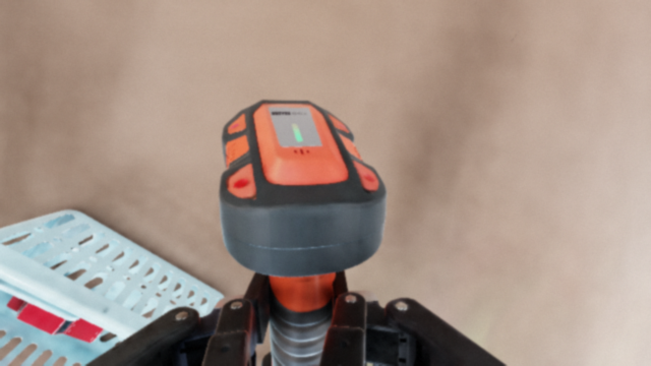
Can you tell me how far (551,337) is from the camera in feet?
2.015

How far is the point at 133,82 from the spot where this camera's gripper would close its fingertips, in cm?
35.5

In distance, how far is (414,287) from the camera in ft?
1.695

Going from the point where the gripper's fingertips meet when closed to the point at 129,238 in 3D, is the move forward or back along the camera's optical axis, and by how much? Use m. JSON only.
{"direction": "forward", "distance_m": 0.241}

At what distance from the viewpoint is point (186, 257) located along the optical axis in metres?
0.423

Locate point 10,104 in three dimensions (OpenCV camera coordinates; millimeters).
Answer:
(-371, -93, 345)

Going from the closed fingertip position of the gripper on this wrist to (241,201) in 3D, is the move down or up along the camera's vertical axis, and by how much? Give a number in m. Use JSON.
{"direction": "up", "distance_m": 0.045}

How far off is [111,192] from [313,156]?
15.18 inches

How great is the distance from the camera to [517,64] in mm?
475

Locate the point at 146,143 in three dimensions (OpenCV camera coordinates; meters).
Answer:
(-0.234, -0.051, 0.384)

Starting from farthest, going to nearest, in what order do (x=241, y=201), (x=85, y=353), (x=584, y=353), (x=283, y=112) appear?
(x=584, y=353)
(x=85, y=353)
(x=283, y=112)
(x=241, y=201)

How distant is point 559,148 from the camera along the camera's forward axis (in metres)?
0.525

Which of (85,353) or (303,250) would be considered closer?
(303,250)

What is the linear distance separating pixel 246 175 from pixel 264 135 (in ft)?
0.098

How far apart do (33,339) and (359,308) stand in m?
0.503

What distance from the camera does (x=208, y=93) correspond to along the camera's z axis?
387 millimetres

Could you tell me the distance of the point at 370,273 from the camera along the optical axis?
0.493 meters

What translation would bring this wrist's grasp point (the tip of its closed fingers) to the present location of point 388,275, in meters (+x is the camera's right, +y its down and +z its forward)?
(0.119, 0.106, 0.340)

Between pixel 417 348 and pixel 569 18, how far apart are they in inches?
24.14

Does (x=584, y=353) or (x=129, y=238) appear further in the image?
(x=584, y=353)

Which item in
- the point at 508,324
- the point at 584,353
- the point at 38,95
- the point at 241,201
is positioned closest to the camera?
the point at 241,201

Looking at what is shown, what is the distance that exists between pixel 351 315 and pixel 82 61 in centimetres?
43.5

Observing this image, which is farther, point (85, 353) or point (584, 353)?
point (584, 353)

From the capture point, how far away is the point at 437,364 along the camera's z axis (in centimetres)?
9.0

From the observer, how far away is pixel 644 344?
684 mm

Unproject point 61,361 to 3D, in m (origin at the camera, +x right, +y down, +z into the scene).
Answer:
(-0.373, 0.252, 0.414)

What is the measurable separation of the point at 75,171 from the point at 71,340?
0.782 ft
